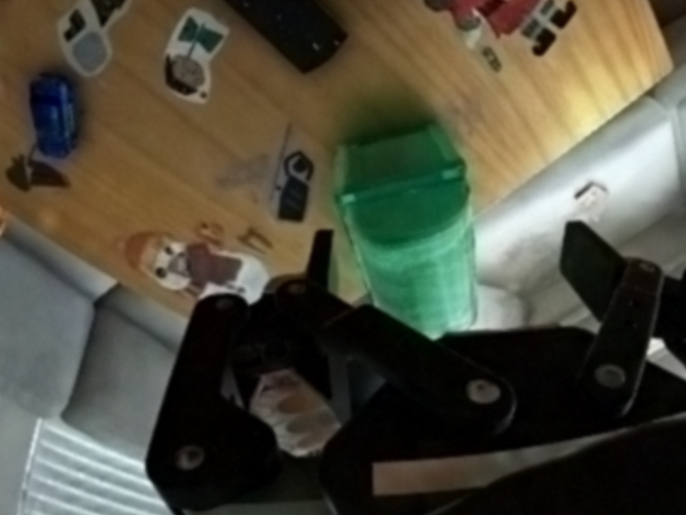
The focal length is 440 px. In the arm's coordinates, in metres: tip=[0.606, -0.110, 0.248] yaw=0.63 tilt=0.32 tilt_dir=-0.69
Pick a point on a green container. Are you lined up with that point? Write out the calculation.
Green container: pixel (433, 271)
Where the gripper would land: (390, 83)
Gap right in the picture ≈ 0.011 m
Gap up in the picture ≈ -0.078 m
Picture right, in the arm's axes = (cos(yaw), sin(yaw)) = (cos(0.63), sin(0.63)) = (0.808, 0.589)
Picture up, in the arm's axes = (-sin(yaw), cos(yaw)) = (-0.589, 0.808)
Move = gap right × picture right + gap up × picture up = 0.011 × (0.808, 0.589) + (-0.078) × (-0.589, 0.808) = (0.055, -0.057) m
New position = tip + move = (0.606, -0.110) + (0.055, -0.057) = (0.661, -0.167) m
Length of the move = √(0.055² + (-0.057)²) = 0.079 m
Lined up (within 0.02 m)? 0.079 ≥ 0.02, so no
